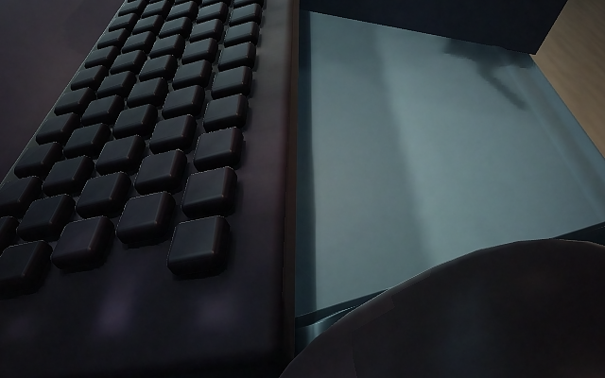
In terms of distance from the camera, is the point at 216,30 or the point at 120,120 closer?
the point at 120,120

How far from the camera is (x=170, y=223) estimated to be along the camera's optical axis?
13.0cm

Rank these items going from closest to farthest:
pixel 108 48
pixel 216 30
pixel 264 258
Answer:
1. pixel 264 258
2. pixel 216 30
3. pixel 108 48

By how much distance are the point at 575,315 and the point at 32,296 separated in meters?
0.130

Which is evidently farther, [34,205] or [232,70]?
[232,70]

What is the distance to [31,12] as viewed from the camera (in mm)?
306

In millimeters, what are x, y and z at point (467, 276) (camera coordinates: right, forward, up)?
(23, 63, -12)

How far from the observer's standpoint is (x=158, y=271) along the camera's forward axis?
11.9 centimetres

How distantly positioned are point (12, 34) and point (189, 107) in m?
0.196

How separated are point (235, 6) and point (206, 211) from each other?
134 mm

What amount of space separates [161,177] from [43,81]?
176 millimetres

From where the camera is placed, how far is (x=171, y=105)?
6.53 inches

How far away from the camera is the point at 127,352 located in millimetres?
104

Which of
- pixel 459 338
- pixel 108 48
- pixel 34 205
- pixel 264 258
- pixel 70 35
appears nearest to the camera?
pixel 459 338

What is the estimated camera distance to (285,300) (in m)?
0.106

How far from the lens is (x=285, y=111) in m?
0.155

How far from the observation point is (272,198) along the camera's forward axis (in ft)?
0.412

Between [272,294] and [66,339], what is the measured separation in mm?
53

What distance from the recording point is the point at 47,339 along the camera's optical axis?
0.371 feet

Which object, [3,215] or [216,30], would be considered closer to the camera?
[3,215]

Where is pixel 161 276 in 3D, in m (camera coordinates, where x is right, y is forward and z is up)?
(-0.036, 0.117, -0.023)

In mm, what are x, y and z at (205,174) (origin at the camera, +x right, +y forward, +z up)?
(-28, 131, 4)
